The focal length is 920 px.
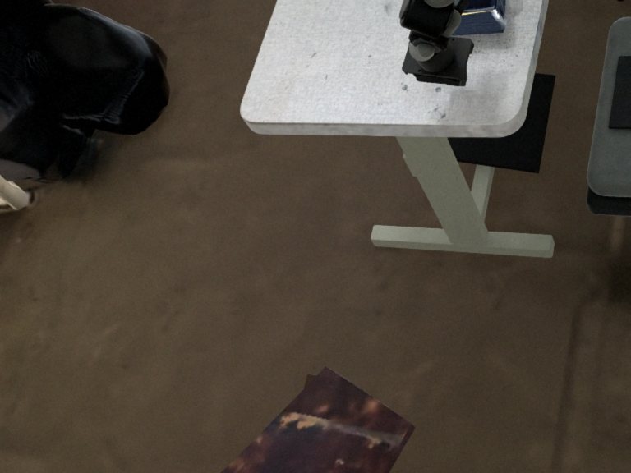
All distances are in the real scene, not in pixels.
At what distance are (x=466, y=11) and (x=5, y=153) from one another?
67.52 inches

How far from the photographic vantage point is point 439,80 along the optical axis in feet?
4.72

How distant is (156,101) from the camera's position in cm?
277.0

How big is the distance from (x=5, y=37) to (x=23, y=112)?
224 mm

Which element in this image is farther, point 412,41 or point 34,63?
point 34,63

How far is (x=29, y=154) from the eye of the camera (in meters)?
2.78

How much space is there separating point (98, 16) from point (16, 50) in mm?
261

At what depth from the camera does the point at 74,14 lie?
2.73 metres

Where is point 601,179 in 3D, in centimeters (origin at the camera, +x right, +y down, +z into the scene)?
(62.4, -12.5, 202.1)

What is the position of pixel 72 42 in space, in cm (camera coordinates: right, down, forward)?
(-71.4, -57.2, 272.0)

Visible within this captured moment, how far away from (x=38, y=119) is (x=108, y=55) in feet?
1.01

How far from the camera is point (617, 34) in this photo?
2174 mm

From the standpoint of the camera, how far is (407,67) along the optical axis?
144.6cm

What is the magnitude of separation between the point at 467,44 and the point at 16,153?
69.60 inches

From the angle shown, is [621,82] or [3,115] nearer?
[621,82]

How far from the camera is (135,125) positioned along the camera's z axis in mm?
2796

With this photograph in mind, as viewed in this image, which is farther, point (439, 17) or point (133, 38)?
point (133, 38)

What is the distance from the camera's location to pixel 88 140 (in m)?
2.93

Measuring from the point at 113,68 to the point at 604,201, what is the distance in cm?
144.2

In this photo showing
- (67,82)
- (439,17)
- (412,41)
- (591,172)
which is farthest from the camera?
(67,82)

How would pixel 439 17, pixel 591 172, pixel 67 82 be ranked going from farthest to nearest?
pixel 67 82 > pixel 591 172 > pixel 439 17

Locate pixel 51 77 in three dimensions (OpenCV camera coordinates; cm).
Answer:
(-78.0, -47.0, 273.2)

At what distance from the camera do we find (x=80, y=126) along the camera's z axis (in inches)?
111.98
